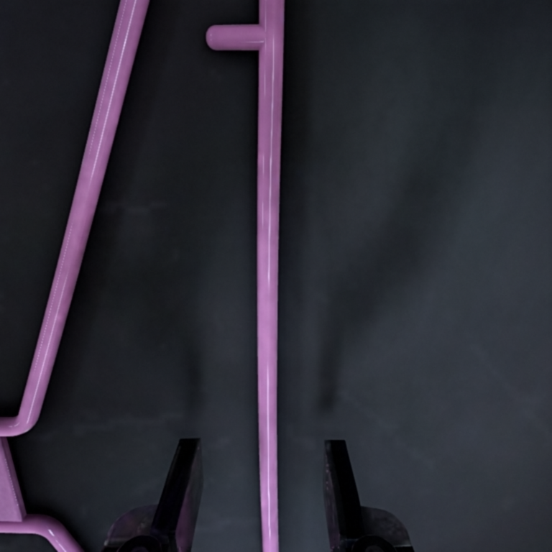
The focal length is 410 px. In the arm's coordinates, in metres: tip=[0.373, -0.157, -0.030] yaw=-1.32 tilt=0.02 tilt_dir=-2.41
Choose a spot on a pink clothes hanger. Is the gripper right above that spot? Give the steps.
Pink clothes hanger: at (129, 19)
Going straight down, the gripper lands at: (263, 440)
Offset right in the picture ~ -0.034 m
Offset up in the picture ~ 0.138 m
Picture right, in the arm's axes = (cos(yaw), sin(yaw)) = (cos(-1.32), sin(-1.32)) = (0.248, -0.969)
Picture up, in the arm's axes = (-sin(yaw), cos(yaw)) = (0.969, 0.248)
Move = offset right * picture right + offset up * picture up = -0.034 * (0.248, -0.969) + 0.138 * (0.969, 0.248) = (0.125, 0.067) m
New position = tip + move = (0.373, -0.157) + (0.125, 0.067) = (0.498, -0.090) m
Length of the move = sqrt(0.125**2 + 0.067**2) = 0.142 m
Lined up (within 0.02 m)? 0.142 >= 0.02, so no
